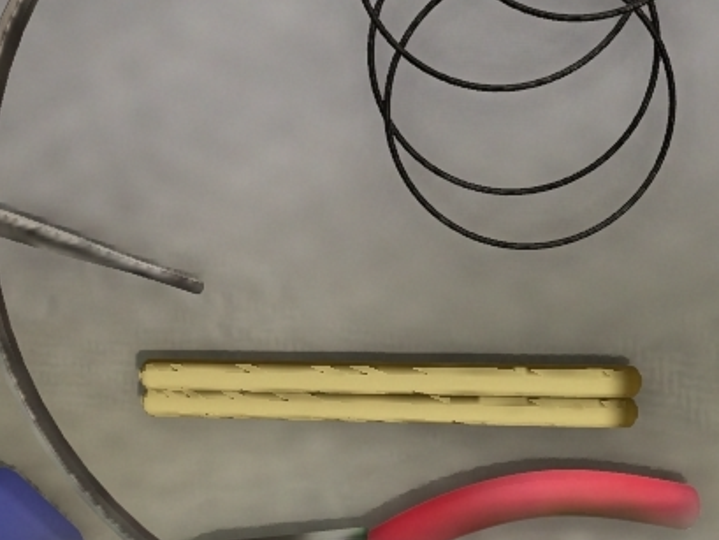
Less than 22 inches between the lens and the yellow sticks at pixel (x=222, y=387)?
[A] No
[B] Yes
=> B
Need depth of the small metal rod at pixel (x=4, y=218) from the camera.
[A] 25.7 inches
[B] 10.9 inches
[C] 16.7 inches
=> B
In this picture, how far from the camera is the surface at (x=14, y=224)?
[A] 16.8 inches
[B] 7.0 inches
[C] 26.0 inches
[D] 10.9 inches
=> D
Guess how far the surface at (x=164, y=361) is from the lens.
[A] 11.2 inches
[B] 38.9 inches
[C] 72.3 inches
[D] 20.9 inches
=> A
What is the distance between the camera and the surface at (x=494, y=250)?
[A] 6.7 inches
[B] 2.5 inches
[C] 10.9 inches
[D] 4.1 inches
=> C
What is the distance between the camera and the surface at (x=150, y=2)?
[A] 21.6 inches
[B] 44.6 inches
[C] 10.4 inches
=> C
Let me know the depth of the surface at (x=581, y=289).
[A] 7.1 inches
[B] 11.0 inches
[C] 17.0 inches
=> B
